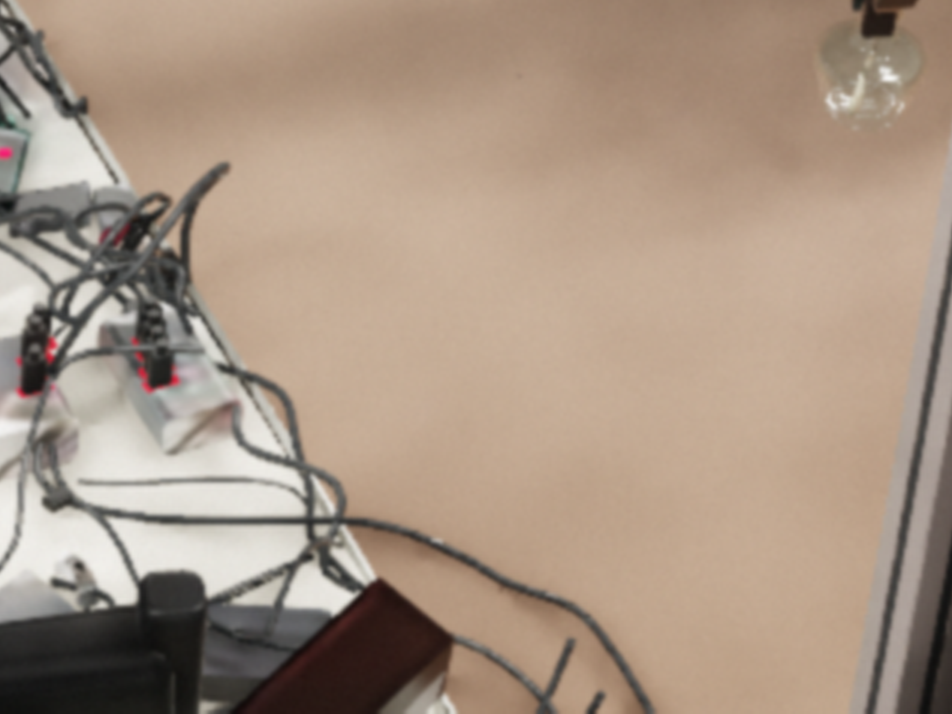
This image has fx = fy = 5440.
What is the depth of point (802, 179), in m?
3.750
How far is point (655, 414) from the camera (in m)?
3.539
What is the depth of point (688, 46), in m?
3.852
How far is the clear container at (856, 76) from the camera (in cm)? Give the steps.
Real size ~ 7.6 cm
Edges: (819, 82), (927, 65)
Size in the image = sqrt((927 - 819)**2 + (82 - 65)**2) = 109 px
Distance = focal length * real size / size in the image = 5440 * 7.6 / 109 = 379.3 cm
